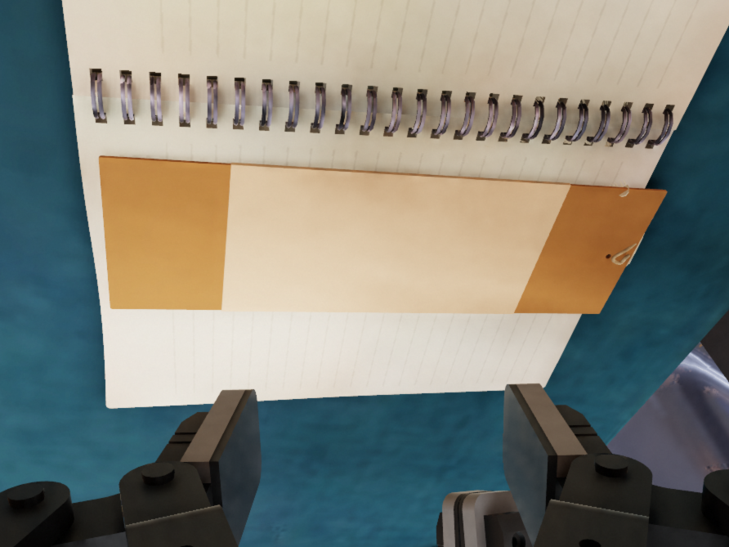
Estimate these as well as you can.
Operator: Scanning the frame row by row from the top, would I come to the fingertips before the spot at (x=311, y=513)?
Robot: Yes.
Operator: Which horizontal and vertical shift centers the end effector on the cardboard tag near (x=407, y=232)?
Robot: Adjust 0.5 inches to the right and 0.9 inches up.
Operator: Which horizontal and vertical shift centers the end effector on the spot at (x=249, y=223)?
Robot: Adjust 1.8 inches to the left and 1.1 inches up.
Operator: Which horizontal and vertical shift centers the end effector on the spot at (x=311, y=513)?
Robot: Adjust 1.5 inches to the left and 6.3 inches down.
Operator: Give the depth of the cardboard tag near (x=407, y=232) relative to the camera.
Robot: Roughly 10.8 inches.
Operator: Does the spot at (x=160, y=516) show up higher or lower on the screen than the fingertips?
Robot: The spot at (x=160, y=516) is lower in the image.
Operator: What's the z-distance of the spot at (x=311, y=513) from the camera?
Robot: Roughly 16.7 inches.
